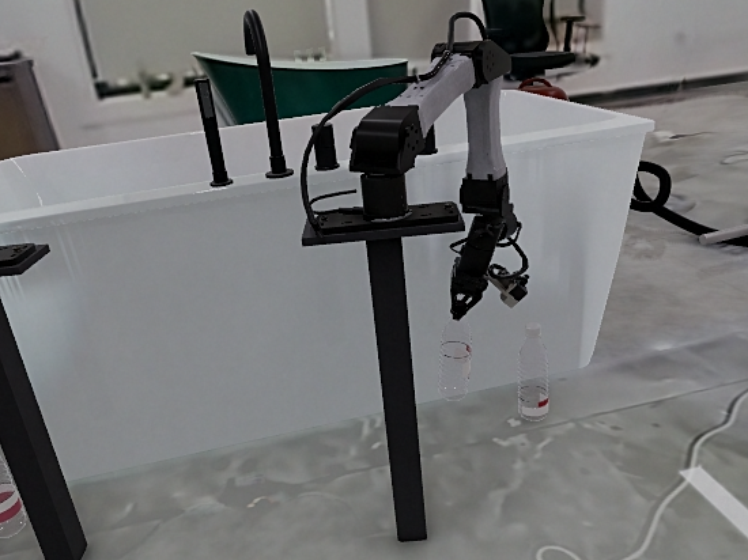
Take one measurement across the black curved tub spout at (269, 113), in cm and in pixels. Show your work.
Real size: about 30.8 cm
Opposite edges: (252, 9), (280, 177)
Size in pixels = sqrt((280 - 252)^2 + (177 - 9)^2) = 170 px
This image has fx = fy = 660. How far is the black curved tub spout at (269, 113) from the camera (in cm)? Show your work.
Depth = focal length * real size / size in pixels = 660 * 30.8 / 170 = 119.6 cm
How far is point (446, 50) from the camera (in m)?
1.009
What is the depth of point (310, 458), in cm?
138.6
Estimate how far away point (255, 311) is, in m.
1.353
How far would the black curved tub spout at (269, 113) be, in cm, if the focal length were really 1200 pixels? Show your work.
Depth = focal length * real size / size in pixels = 1200 * 30.8 / 170 = 217.4 cm
